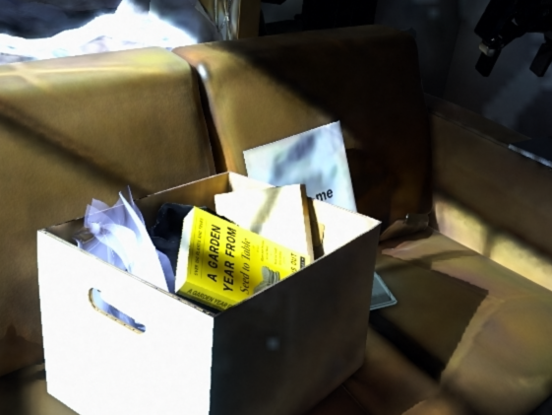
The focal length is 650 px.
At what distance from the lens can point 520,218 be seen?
1386 mm

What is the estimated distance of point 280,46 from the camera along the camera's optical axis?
1.279 m

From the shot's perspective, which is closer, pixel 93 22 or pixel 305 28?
pixel 93 22

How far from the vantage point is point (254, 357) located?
0.800m

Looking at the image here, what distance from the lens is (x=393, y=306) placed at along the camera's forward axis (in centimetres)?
120.3

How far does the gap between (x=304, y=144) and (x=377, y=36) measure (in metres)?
0.358

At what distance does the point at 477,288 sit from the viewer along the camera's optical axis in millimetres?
1272

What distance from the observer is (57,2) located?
1.883m

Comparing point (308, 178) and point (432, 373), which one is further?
point (308, 178)

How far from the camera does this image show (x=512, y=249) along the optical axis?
4.662 feet

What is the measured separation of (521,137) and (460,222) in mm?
238

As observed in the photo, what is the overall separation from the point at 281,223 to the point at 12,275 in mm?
416

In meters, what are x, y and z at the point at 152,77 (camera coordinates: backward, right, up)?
(-1.093, -0.207, 0.217)

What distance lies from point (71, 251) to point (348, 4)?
1.633 meters

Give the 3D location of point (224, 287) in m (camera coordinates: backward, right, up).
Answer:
(-0.887, -0.070, -0.108)

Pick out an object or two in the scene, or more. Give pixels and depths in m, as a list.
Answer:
- white box (181, 398): 0.778 m

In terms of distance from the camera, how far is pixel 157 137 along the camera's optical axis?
108.7 centimetres

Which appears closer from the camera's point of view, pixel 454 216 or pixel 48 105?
pixel 48 105
